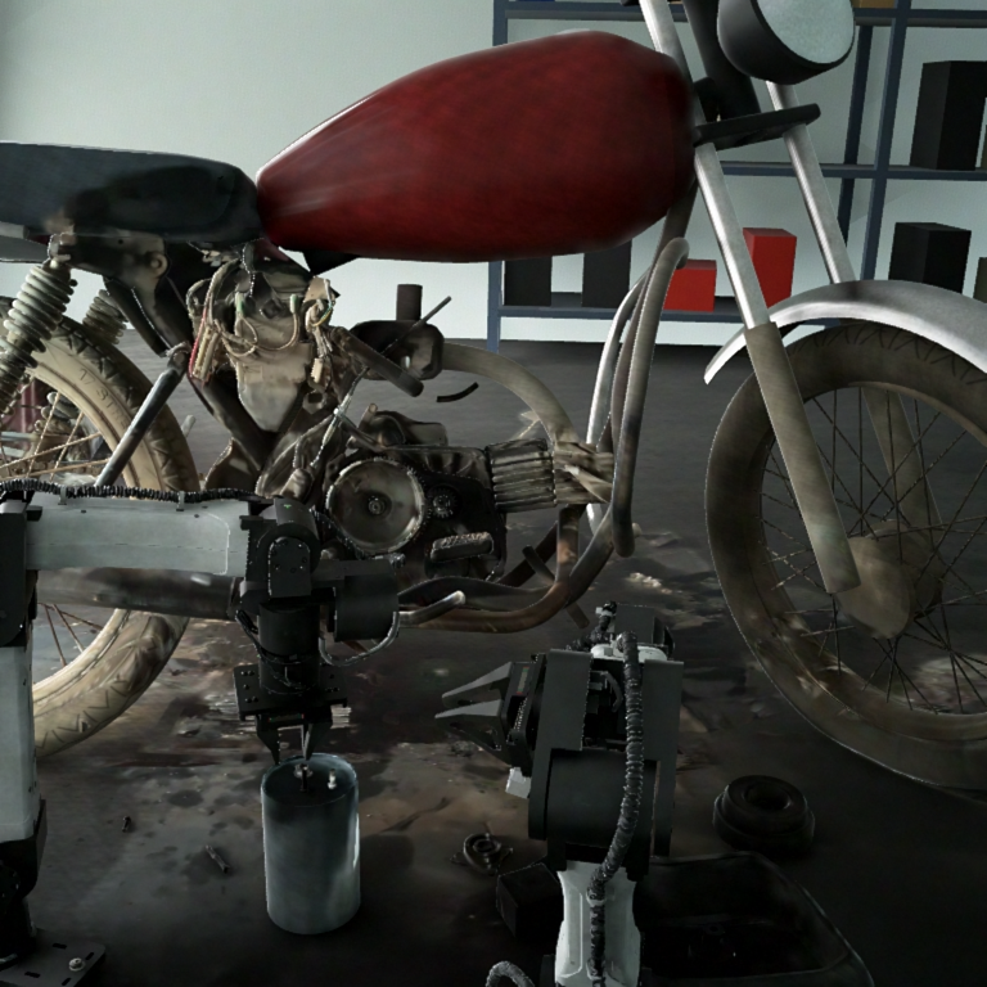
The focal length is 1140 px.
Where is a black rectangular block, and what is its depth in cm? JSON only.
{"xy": [519, 897], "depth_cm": 114.6}
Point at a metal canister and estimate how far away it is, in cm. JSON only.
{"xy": [310, 846], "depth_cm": 111.4}
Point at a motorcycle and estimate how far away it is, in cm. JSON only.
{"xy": [564, 170], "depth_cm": 124.8}
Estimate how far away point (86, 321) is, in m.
1.477
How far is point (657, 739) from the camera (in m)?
0.727
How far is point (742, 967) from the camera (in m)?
1.106
